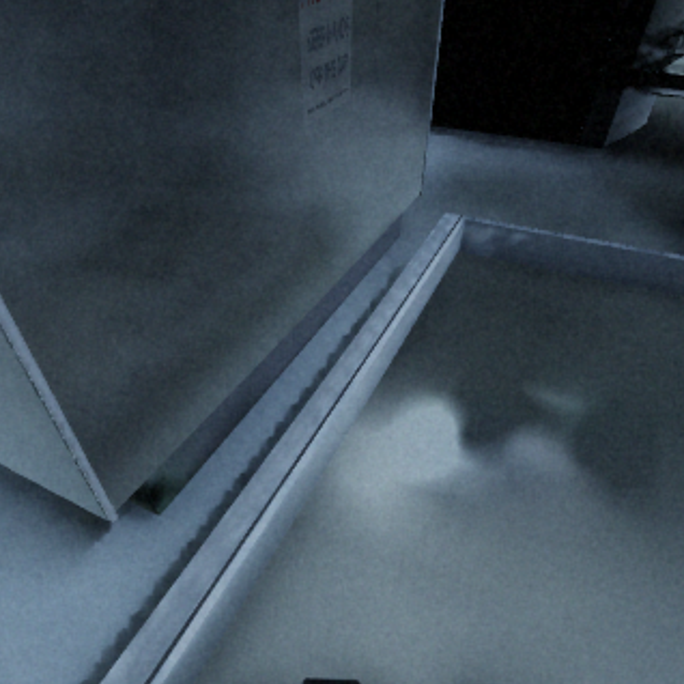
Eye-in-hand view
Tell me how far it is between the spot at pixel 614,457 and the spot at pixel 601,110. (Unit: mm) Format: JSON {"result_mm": 249}
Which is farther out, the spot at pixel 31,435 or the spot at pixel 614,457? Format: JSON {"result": "spot at pixel 614,457"}
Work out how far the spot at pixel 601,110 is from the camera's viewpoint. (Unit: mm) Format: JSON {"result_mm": 292}
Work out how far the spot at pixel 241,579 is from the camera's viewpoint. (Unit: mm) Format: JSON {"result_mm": 81}
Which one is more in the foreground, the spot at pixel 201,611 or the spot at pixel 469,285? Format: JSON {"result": "spot at pixel 201,611"}
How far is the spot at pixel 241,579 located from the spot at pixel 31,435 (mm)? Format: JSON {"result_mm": 43}
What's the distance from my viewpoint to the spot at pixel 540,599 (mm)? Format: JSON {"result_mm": 87}
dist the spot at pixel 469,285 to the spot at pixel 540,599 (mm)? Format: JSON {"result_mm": 103}
